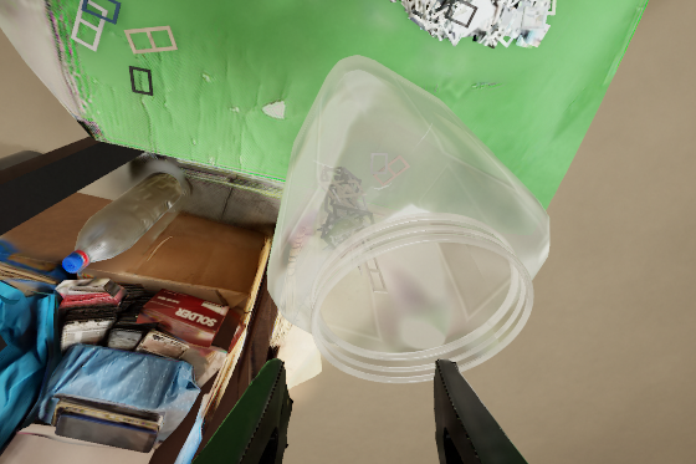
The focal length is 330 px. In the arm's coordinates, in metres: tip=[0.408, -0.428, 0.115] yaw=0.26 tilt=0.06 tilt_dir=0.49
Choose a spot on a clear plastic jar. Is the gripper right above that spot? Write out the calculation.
Clear plastic jar: pixel (369, 176)
Where the gripper would land: (345, 148)
Gap right in the picture: about 0.005 m
Gap up in the picture: about 0.042 m (measured in the arm's xy plane; from this camera angle, the point appears below the landing spot)
Picture right, in the arm's axes = (cos(yaw), sin(yaw)) = (cos(0.26), sin(0.26)) = (0.966, 0.257)
Picture up, in the arm's axes = (-sin(yaw), cos(yaw)) = (-0.257, 0.966)
Move = gap right * picture right + gap up * picture up = 0.005 * (0.966, 0.257) + 0.042 * (-0.257, 0.966) = (-0.006, 0.042) m
Target = tip + move = (0.408, -0.428) + (-0.006, 0.042) = (0.402, -0.386) m
Length of the move = sqrt((-0.006)^2 + 0.042^2) = 0.042 m
Lined up (within 0.02 m)? 0.042 >= 0.02, so no
